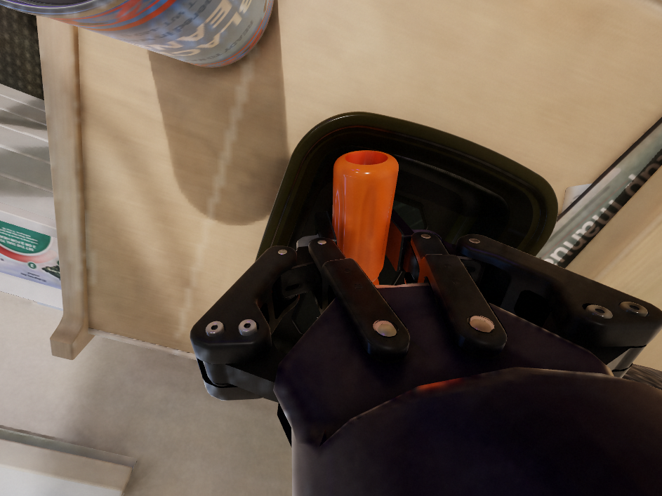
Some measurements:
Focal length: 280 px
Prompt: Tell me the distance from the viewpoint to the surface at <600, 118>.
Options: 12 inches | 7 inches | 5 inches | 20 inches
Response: 7 inches

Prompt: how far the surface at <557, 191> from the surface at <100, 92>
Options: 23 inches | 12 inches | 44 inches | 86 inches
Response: 12 inches

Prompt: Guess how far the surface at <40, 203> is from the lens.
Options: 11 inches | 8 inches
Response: 11 inches

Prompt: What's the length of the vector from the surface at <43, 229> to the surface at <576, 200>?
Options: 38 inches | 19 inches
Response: 19 inches

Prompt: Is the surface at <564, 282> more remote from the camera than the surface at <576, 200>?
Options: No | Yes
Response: No

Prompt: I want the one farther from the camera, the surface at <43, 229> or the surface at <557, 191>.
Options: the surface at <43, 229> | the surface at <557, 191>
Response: the surface at <43, 229>

